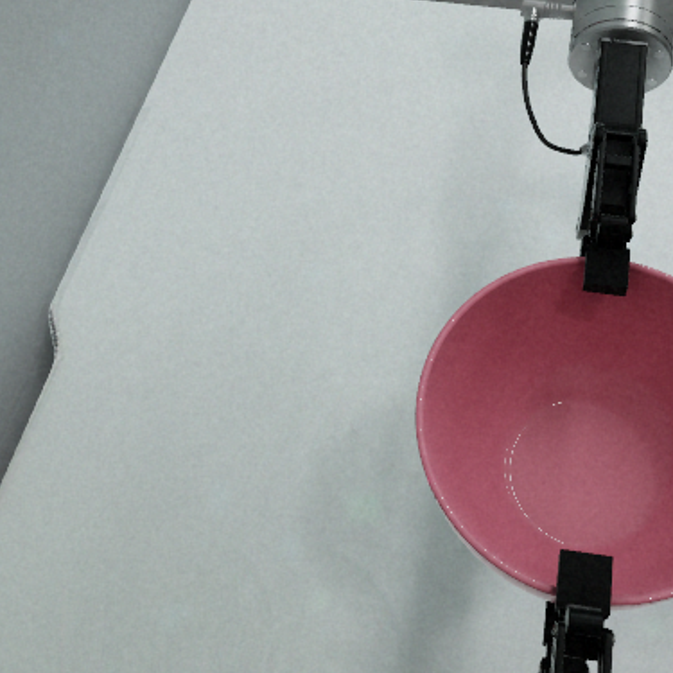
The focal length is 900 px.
Q1. how far away is the spot at pixel (621, 103) from the camera in this shot
Answer in a sentence.
A1. The estimated depth of the spot at pixel (621, 103) from the camera is 41.4 centimeters.

Q2. How distant is the spot at pixel (621, 103) from the spot at pixel (13, 214)? Answer in a sentence.
A2. The direct distance between the spot at pixel (13, 214) and the spot at pixel (621, 103) works out to 48.1 centimeters.

Q3. Where along the depth axis is the spot at pixel (578, 318), counting from the camera? Answer in a sentence.
A3. The distance from the camera to the spot at pixel (578, 318) is 40.6 centimeters.

